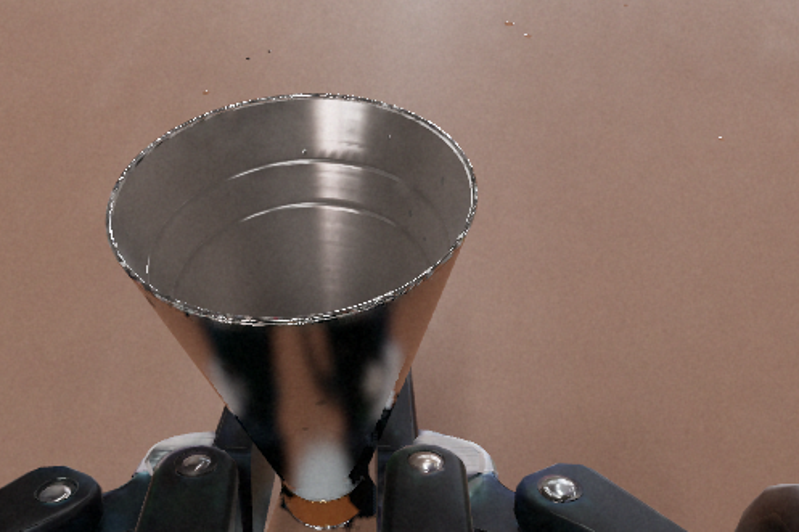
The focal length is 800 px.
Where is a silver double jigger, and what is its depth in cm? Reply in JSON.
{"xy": [280, 230], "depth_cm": 12.9}
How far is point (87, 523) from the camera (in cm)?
10.8
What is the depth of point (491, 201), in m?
0.318
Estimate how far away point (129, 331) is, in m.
0.262
